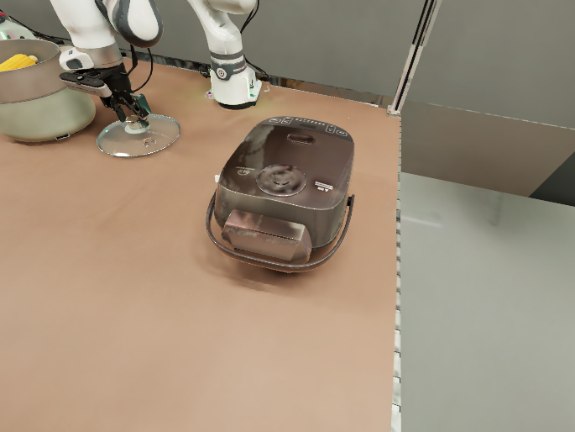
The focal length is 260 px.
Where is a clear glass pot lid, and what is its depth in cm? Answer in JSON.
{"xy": [133, 142], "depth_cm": 78.1}
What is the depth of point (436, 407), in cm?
103.8
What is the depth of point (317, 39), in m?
1.472
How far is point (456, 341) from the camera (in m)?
1.207
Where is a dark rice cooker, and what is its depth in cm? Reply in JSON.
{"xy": [291, 180], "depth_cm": 46.6}
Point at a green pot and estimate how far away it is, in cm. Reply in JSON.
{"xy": [60, 120], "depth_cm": 76.3}
